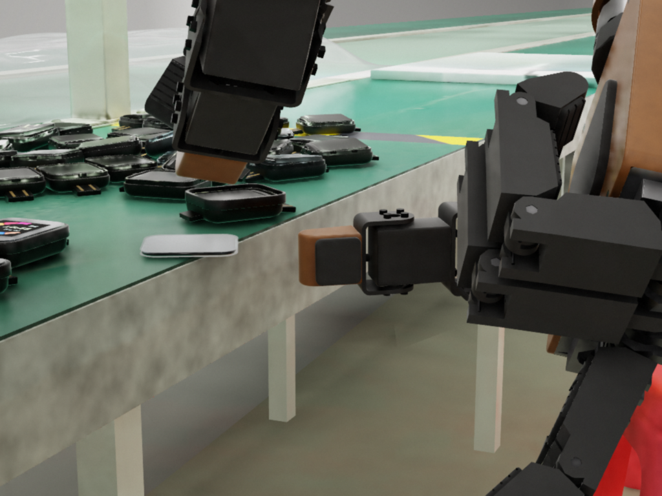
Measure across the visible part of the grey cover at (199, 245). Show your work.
Actual size ≈ 4.1 cm
Endpoints: (141, 246), (237, 245)
Size in the image = √((237 − 141)² + (246 − 245)²) = 96 px
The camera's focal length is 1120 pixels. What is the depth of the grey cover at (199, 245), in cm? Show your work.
Distance = focal length × actual size / size in the image = 1120 × 4.1 / 96 = 47.8 cm
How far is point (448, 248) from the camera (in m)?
0.529
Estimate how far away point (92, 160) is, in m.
0.664
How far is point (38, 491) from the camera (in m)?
1.972
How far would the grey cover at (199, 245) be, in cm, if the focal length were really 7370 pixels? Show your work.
Distance = focal length × actual size / size in the image = 7370 × 4.1 / 96 = 314.8 cm
